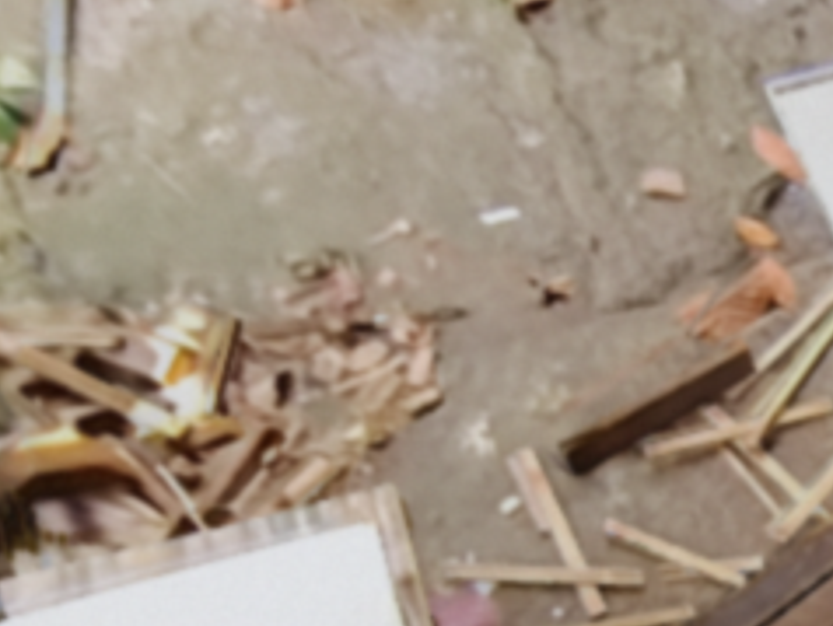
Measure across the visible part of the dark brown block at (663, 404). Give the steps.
Actual span ~ 30.9 cm
Opposite edges: (566, 461), (751, 353)
Span in pixels = sqrt((751 - 566)**2 + (461 - 353)**2) = 214 px
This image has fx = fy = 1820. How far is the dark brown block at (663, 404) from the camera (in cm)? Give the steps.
Distance from the camera = focal length * actual span / span in pixels = 1820 * 30.9 / 214 = 262.8 cm
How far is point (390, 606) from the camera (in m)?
2.064
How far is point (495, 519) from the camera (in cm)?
260.7
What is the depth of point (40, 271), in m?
3.081
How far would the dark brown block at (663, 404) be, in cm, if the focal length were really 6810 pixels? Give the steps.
Distance from the camera = focal length * actual span / span in pixels = 6810 * 30.9 / 214 = 983.3 cm
